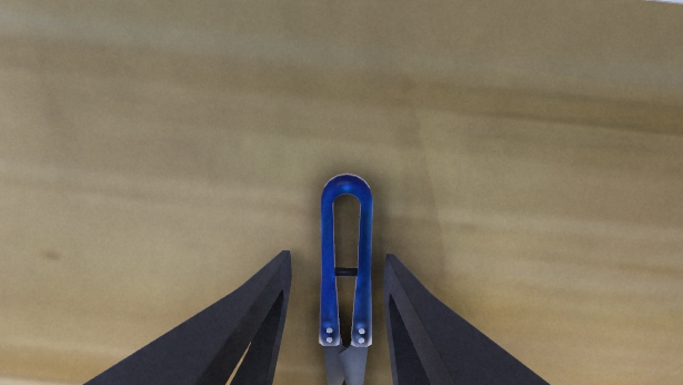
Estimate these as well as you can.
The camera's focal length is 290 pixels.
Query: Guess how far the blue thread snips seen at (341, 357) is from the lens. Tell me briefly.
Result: The depth of the blue thread snips seen at (341, 357) is 128 millimetres.
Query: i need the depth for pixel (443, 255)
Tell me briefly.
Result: The camera sees pixel (443, 255) at a depth of 122 millimetres.
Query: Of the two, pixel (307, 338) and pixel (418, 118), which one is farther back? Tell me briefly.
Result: Between pixel (307, 338) and pixel (418, 118), the more distant from the lens is pixel (307, 338).
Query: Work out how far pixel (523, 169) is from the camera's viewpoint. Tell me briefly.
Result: The depth of pixel (523, 169) is 113 millimetres.
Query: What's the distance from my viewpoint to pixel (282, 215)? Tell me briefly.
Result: Pixel (282, 215) sits 120 millimetres from the camera.
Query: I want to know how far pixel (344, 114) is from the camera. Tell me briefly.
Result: Measured from the camera, pixel (344, 114) is 110 millimetres away.
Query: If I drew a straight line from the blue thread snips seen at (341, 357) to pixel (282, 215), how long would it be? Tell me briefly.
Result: Going straight from the blue thread snips seen at (341, 357) to pixel (282, 215) covers 68 millimetres.
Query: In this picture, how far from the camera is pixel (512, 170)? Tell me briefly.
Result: The range from the camera to pixel (512, 170) is 113 millimetres.
